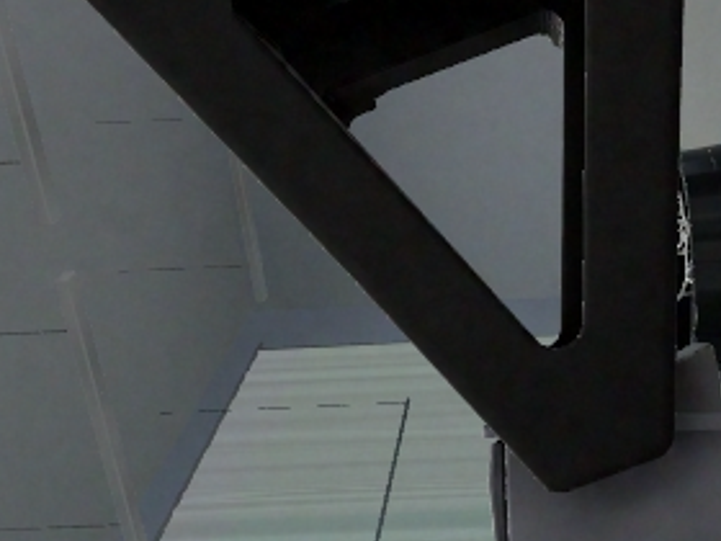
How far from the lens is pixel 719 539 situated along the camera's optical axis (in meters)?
0.109

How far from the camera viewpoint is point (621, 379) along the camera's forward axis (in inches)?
4.16

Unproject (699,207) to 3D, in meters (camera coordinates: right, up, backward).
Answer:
(0.284, 0.053, -0.830)

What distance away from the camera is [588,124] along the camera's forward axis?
0.338 ft

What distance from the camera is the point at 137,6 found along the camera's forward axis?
0.341 feet

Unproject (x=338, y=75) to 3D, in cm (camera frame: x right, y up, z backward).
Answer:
(-0.2, 2.7, -14.8)

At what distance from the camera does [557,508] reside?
4.45 inches

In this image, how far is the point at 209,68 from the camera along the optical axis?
4.13 inches

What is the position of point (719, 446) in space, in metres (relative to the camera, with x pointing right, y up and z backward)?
(0.040, -0.020, -0.109)

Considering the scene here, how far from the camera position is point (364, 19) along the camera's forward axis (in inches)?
5.84

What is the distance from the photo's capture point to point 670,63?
101 millimetres

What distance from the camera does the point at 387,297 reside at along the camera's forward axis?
0.357ft

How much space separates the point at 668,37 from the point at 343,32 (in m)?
0.060
